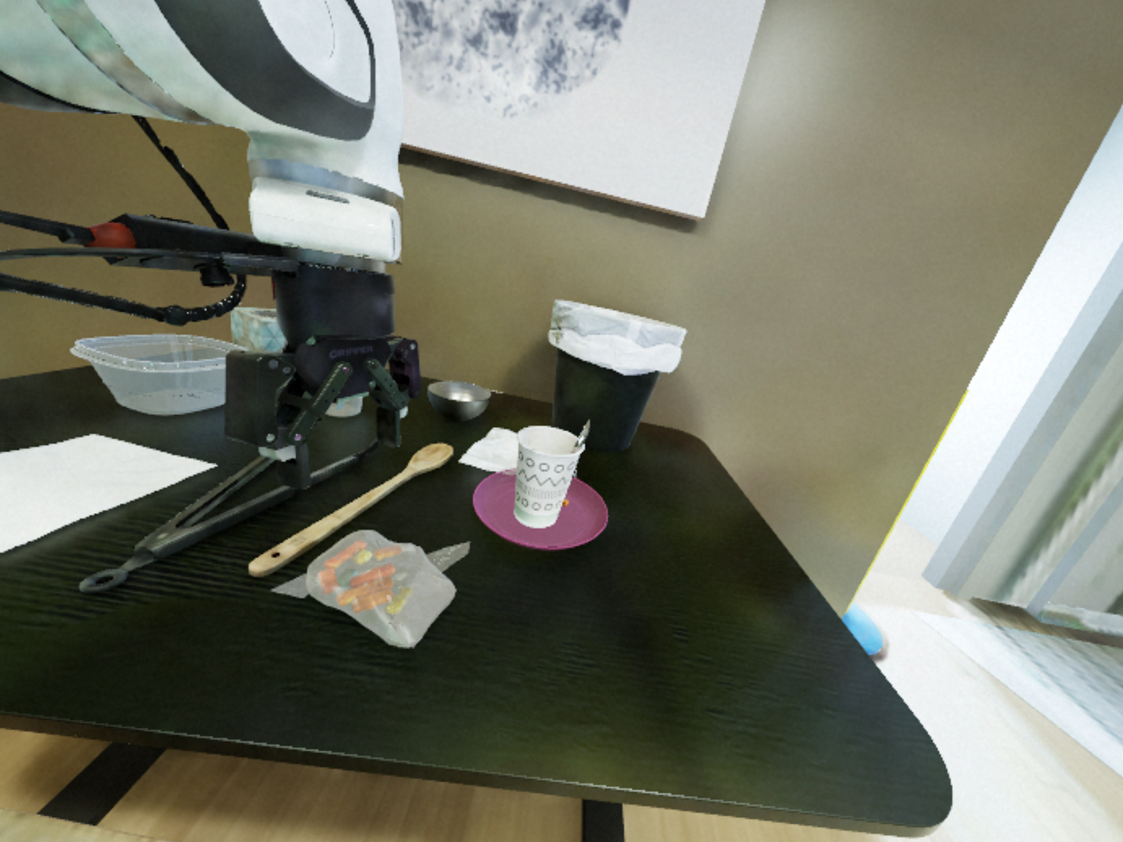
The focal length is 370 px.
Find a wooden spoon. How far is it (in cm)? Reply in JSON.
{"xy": [286, 551], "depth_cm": 35.6}
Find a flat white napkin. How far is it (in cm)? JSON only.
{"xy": [104, 468], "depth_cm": 41.4}
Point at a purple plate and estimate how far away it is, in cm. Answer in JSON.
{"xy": [502, 520], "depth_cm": 47.8}
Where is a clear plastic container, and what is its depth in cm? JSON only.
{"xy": [190, 386], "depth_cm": 54.1}
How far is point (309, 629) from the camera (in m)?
0.30
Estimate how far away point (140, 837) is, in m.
0.15
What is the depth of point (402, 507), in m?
0.47
